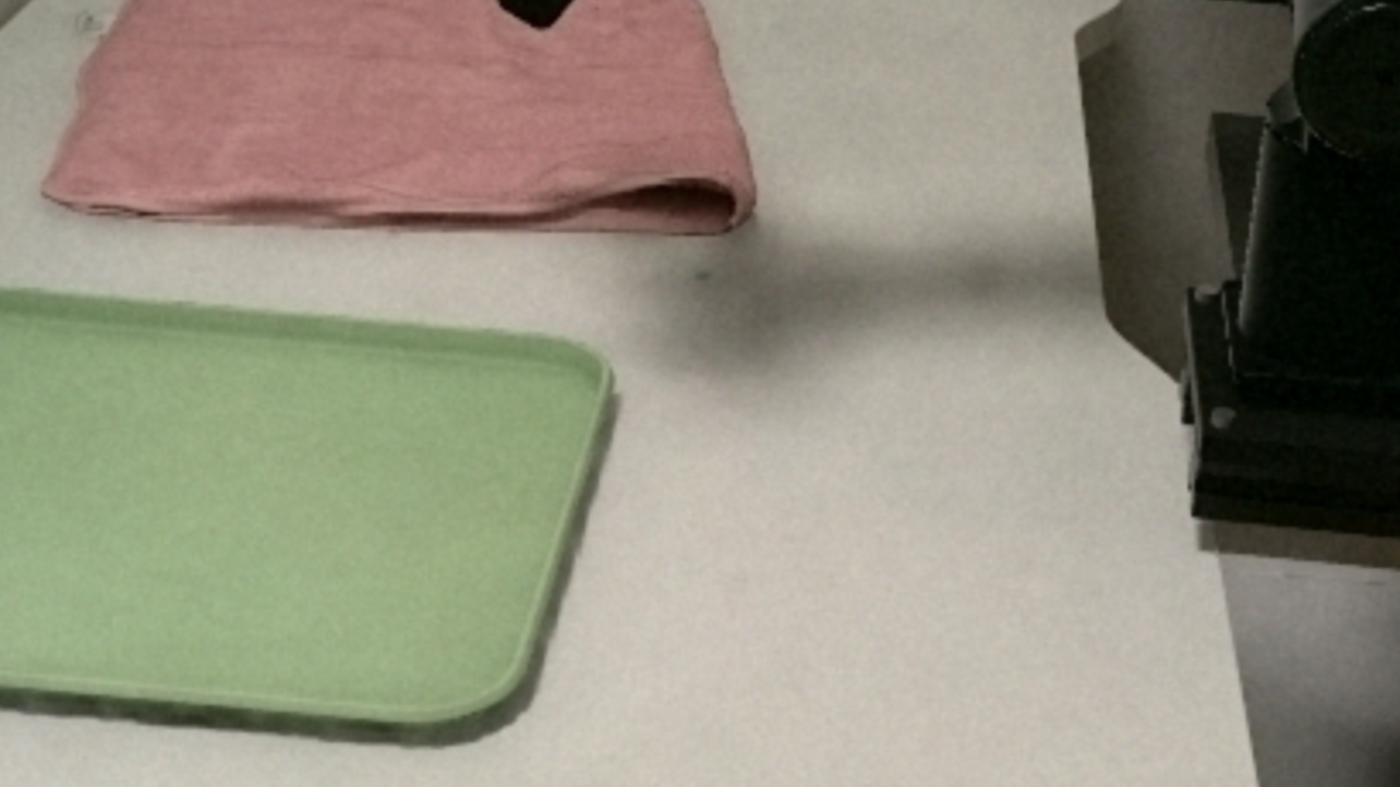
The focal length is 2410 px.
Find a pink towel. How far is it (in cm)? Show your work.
Pixel: (179, 100)
Edge pixels: (75, 88), (729, 88)
Size in the image = 729 − 75 = 654 px
Actual size ≈ 32.8 cm
Distance from the camera = focal length × actual size ÷ size in the image = 2410 × 32.8 ÷ 654 = 120.9 cm
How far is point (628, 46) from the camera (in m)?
1.301
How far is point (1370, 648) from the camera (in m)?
1.579
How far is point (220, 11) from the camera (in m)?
1.305
